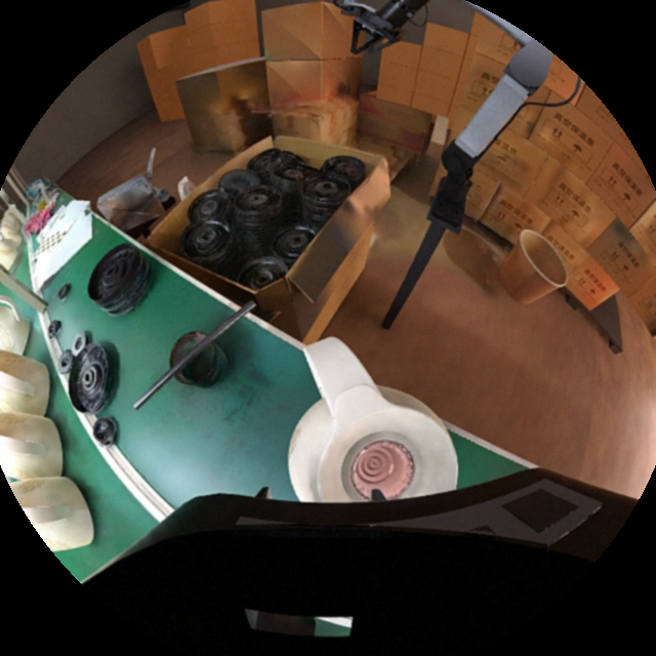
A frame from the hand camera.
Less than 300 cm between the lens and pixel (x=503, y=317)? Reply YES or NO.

YES.

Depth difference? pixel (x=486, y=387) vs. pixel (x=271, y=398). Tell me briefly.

Looks like 72.2 cm.

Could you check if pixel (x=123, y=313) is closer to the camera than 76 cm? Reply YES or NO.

YES.

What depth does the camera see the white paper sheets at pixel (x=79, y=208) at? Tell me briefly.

The depth is 56.0 cm.

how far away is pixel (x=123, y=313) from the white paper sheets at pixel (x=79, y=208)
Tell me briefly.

83.9 cm

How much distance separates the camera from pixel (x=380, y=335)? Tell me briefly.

It's roughly 115.1 cm from the lens.

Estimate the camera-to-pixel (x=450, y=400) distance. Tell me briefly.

The camera is 102.6 cm from pixel (x=450, y=400).

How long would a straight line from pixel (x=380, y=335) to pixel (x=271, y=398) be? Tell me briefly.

Just about 89.3 cm.

